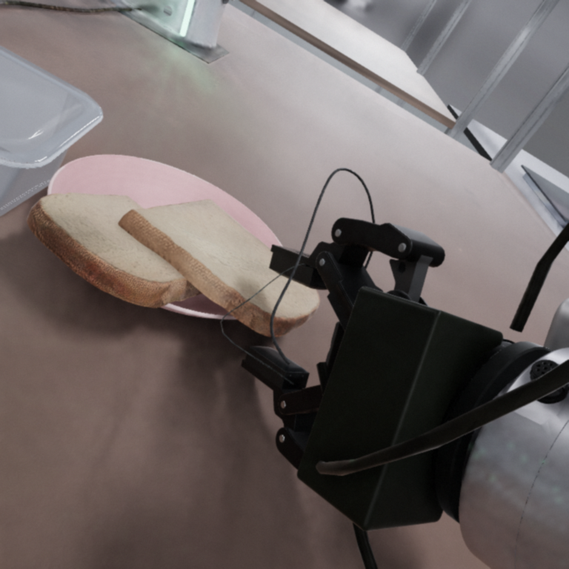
What's the depth to the clear plastic box located at <27, 184>?

37.4 cm

Any idea how far the bread slice located at <91, 233> is from the spot at pixel <433, 344>?

23.1 cm

Tell me how far it is between the spot at pixel <322, 169> and the clear plastic box located at <27, 184>.

50.8 cm

Along the viewing direction, how far away is the spot at pixel <217, 432>?

32.0 cm

The bread slice located at <91, 233> — depth?

32.7 cm

